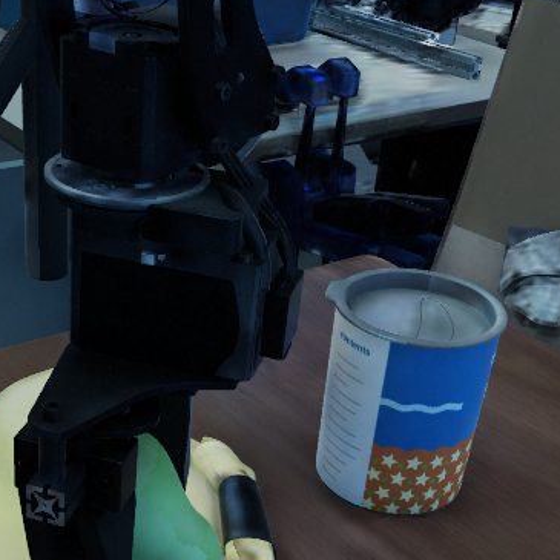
the can at (436, 356) z distance from camera: 15.8 inches.
Euclidean the can at (436, 356)–the surface at (385, 330): 1.1 inches.
camera depth of the surface at (39, 80): 19.7 inches.
depth to the surface at (385, 330): 16.5 inches.
less depth (the surface at (413, 411) vs the surface at (471, 49)): The surface at (413, 411).
